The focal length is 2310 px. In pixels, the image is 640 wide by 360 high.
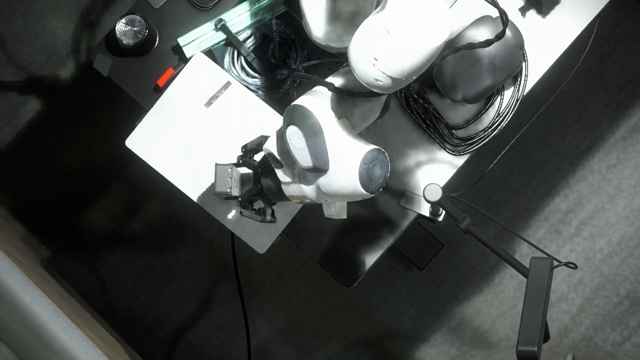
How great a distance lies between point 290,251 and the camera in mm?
4730

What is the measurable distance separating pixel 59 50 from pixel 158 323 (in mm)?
615

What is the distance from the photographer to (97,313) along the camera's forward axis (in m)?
4.74

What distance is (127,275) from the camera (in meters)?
4.75

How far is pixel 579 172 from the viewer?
15.459ft

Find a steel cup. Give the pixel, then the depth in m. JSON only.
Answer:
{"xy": [135, 44], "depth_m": 3.831}

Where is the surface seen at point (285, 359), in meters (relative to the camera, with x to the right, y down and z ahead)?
(-0.071, 0.366, 4.695)

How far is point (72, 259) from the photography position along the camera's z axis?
4.76m

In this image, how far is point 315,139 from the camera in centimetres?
342.6

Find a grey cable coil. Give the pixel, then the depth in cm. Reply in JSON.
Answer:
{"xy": [260, 29], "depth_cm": 385.7}

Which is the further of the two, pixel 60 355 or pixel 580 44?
pixel 580 44

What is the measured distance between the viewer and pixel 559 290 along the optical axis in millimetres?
4675

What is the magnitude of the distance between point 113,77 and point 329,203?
0.51 m

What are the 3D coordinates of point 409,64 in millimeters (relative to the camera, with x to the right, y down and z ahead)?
(125, -160, 3209)

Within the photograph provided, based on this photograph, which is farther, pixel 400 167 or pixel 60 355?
pixel 400 167

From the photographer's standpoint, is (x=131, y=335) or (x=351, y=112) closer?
(x=351, y=112)

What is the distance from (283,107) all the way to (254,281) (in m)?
0.93

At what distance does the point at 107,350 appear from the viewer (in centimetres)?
399.7

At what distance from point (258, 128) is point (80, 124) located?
107.8 cm

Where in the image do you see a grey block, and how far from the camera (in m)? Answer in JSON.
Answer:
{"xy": [224, 179], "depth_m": 3.661}
